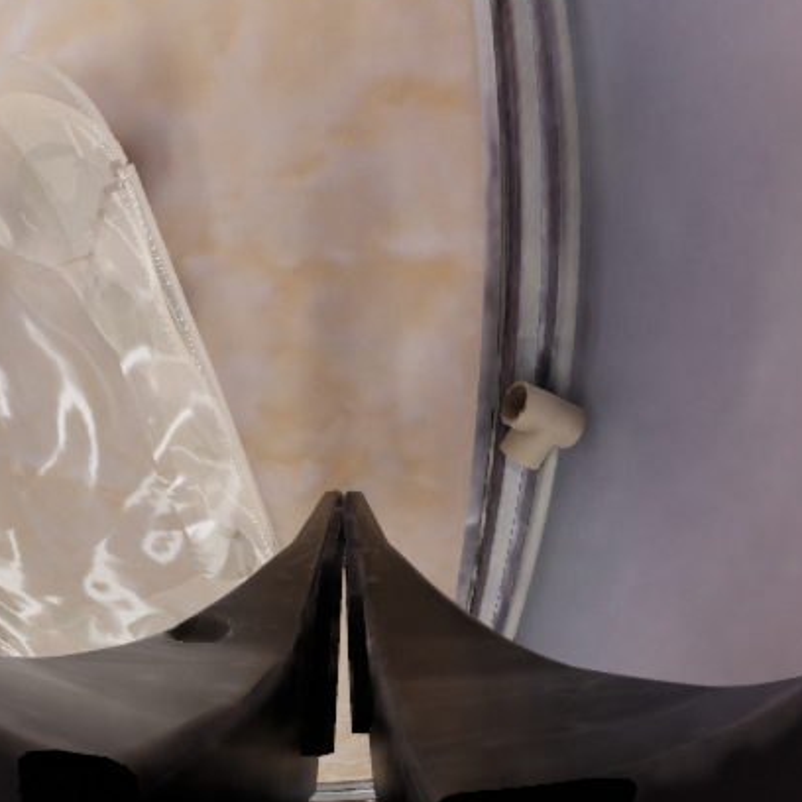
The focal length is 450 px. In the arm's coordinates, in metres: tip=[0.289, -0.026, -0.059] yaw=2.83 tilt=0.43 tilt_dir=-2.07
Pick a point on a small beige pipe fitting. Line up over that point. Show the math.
Small beige pipe fitting: pixel (539, 429)
Going straight down, the gripper lands at: (341, 451)
Gap right in the image: about 0.080 m
Gap up in the image: about -0.010 m (as if seen from straight overhead; perspective puts the point's pixel above the landing spot)
Image right, in the arm's axes = (cos(yaw), sin(yaw)) = (cos(2.83), sin(2.83)) = (-0.952, 0.307)
Image up, in the arm's axes = (-sin(yaw), cos(yaw)) = (-0.307, -0.952)
Move = gap right * image right + gap up * image up = 0.080 * (-0.952, 0.307) + (-0.010) * (-0.307, -0.952) = (-0.073, 0.034) m
New position = tip + move = (0.289, -0.026) + (-0.073, 0.034) = (0.216, 0.008) m
Distance to move = sqrt((-0.073)^2 + 0.034^2) = 0.081 m
Lined up already (within 0.02 m)? 0.081 >= 0.02, so no
